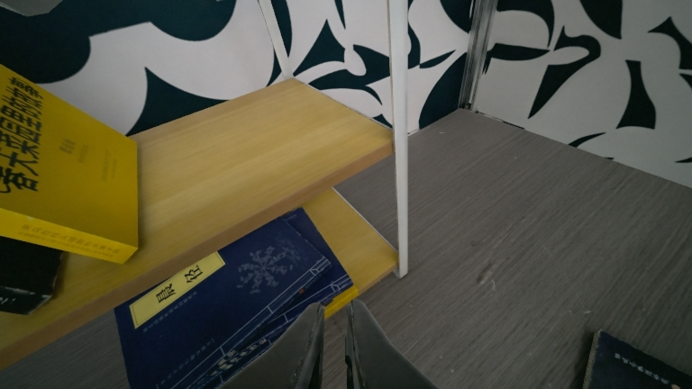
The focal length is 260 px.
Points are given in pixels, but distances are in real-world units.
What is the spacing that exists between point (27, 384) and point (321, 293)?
0.376 metres

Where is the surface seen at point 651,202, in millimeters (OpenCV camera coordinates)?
(427, 11, 358)

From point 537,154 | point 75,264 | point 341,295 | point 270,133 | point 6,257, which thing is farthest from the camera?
point 537,154

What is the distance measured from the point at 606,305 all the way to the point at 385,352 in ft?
1.186

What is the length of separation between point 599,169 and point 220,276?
57.4cm

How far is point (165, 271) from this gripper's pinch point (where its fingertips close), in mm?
104

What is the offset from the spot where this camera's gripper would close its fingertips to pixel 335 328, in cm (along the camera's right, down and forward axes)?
(-0.8, 11.2, 20.7)

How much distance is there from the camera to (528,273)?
31.2cm

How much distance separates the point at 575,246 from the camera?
1.075ft

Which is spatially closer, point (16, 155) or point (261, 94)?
point (16, 155)

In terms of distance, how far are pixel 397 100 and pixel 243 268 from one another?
0.224 metres

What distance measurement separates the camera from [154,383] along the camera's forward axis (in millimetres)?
204

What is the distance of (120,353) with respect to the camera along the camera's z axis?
12.28 inches

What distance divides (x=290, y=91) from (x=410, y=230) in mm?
250

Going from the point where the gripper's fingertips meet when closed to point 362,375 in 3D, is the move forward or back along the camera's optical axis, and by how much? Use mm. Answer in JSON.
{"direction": "back", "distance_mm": 45}

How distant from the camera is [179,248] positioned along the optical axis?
14.0cm

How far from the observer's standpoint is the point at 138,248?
0.144m

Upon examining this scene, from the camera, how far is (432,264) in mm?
338

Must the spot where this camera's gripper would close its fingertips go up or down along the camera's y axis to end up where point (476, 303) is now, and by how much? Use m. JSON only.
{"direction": "down", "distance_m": 0.081}

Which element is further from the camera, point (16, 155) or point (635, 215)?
point (635, 215)

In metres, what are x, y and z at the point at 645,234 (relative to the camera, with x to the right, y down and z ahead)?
(0.380, 0.051, 0.325)

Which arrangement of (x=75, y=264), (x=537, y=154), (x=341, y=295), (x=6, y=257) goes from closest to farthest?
(x=6, y=257) < (x=75, y=264) < (x=341, y=295) < (x=537, y=154)

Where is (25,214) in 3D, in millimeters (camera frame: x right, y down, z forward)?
(-132, 8, 105)

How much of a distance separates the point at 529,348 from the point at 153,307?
0.376m

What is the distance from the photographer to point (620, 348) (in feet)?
0.777

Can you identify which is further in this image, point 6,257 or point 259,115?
point 259,115

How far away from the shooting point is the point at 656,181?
1.251 feet
